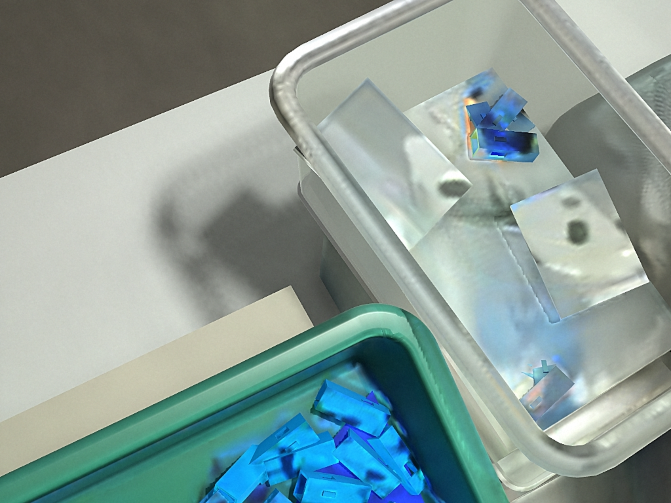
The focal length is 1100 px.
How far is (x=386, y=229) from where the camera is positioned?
1.228ft

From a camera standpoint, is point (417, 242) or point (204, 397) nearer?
point (204, 397)

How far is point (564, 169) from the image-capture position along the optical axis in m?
0.446

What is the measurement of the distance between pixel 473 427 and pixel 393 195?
9.3cm

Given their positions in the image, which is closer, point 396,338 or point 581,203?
point 396,338

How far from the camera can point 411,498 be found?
404 mm

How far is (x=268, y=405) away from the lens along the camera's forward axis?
1.303 ft

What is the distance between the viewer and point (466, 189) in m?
0.421

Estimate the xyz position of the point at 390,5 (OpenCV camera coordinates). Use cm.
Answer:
(2.1, -9.3, 41.7)

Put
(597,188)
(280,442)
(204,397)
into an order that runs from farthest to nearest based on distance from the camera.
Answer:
(597,188) > (280,442) > (204,397)

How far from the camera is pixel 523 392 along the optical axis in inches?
16.07

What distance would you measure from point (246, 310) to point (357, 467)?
80 mm

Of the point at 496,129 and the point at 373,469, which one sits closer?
the point at 373,469

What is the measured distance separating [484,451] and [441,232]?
0.302 ft

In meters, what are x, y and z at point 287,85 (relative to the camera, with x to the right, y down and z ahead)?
(-0.017, -0.060, 0.397)

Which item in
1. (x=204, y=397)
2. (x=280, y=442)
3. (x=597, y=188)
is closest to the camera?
(x=204, y=397)

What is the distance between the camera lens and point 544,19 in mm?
423

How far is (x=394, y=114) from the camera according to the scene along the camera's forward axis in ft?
1.376

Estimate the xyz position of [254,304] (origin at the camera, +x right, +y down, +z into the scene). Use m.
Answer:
(-0.032, 0.021, 0.439)

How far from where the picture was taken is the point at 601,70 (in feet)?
1.349

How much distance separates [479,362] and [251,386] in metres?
0.075

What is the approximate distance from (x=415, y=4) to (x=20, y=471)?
0.220 meters

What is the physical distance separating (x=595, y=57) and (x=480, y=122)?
2.11 inches
